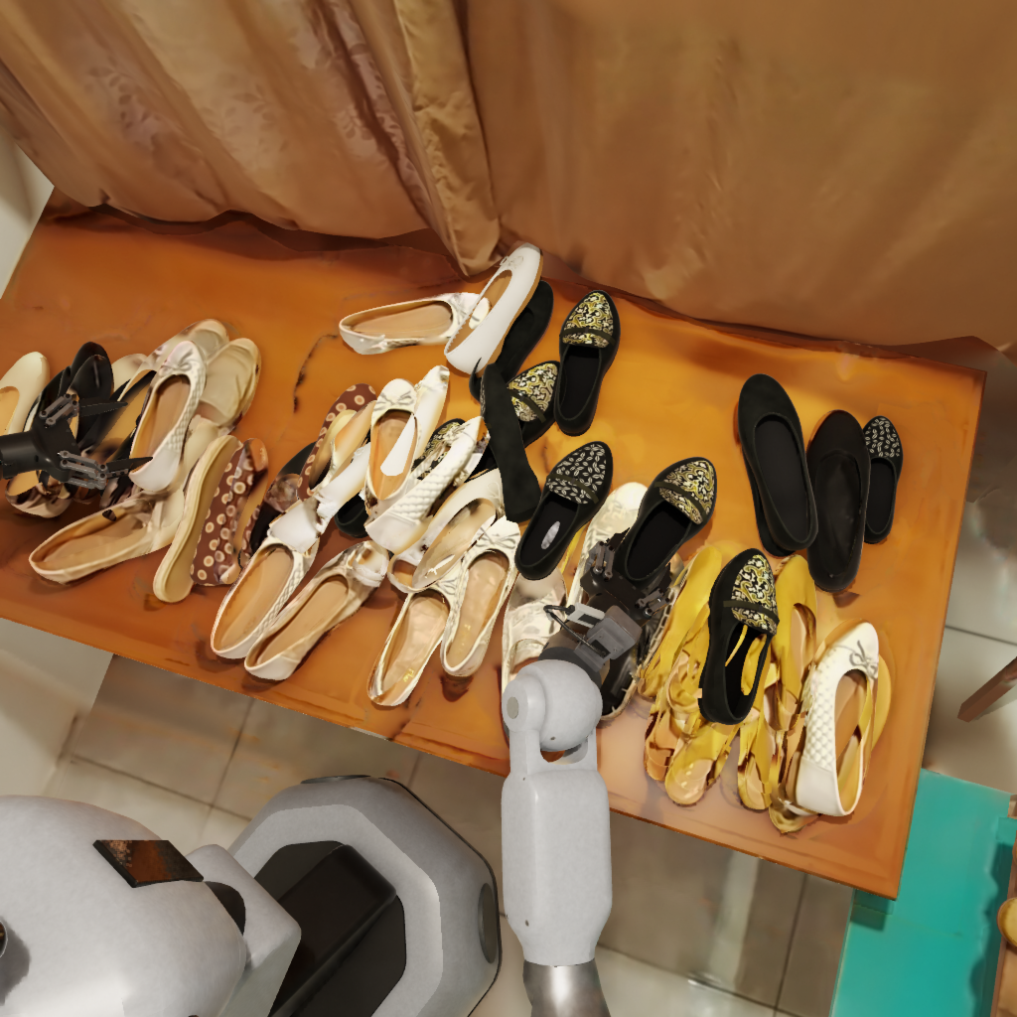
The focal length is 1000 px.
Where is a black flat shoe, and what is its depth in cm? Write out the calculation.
Pixel: (561, 500)
Opposite edges: (542, 493), (584, 525)
Size in pixels = √((584 - 542)² + (525 - 493)²) = 53 px
True size ≈ 7.2 cm
Depth = focal length · true size / size in pixels = 1000 · 7.2 / 53 = 135.8 cm
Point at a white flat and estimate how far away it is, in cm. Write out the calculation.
Pixel: (443, 317)
Opposite edges: (343, 339), (466, 314)
Size in pixels = √((466 - 343)² + (339 - 314)²) = 126 px
True size ≈ 19.1 cm
Depth = focal length · true size / size in pixels = 1000 · 19.1 / 126 = 151.6 cm
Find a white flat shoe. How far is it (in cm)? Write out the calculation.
Pixel: (285, 654)
Opposite edges: (300, 593), (335, 628)
Size in pixels = √((335 - 300)² + (628 - 593)²) = 49 px
True size ≈ 7.2 cm
Depth = focal length · true size / size in pixels = 1000 · 7.2 / 49 = 146.9 cm
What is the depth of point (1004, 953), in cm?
111.4
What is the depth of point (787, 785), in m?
1.24
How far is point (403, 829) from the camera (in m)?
1.80
